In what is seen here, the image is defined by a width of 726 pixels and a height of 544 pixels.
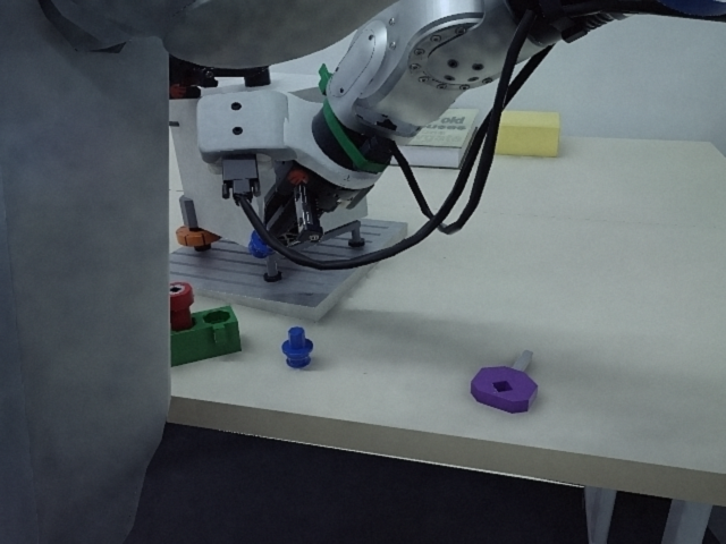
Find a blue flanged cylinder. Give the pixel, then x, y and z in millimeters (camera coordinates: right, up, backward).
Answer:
(296, 349), at (-47, -56, -460)

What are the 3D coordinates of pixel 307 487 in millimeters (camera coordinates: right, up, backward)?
(-119, -469, -1397)

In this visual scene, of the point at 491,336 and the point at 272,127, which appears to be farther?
the point at 491,336

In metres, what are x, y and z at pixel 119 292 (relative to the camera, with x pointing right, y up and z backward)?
(-0.083, -0.007, -0.218)

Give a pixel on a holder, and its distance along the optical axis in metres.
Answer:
[200,342], 0.472 metres

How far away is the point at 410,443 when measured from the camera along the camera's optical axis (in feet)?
1.343

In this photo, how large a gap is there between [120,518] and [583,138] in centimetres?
94.0

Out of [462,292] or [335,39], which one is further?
[462,292]

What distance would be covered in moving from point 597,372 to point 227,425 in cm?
26.1

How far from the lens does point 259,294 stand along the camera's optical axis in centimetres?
54.7

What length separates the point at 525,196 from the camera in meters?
0.789

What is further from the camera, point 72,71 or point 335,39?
point 335,39

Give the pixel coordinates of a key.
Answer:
(521, 394)

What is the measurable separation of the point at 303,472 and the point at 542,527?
520 mm

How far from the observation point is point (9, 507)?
182 millimetres

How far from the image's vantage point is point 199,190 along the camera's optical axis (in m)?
0.599

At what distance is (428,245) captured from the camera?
0.661m

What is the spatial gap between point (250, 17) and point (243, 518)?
130.7 cm

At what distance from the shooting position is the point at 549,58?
3.430 feet

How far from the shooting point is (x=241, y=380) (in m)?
0.456
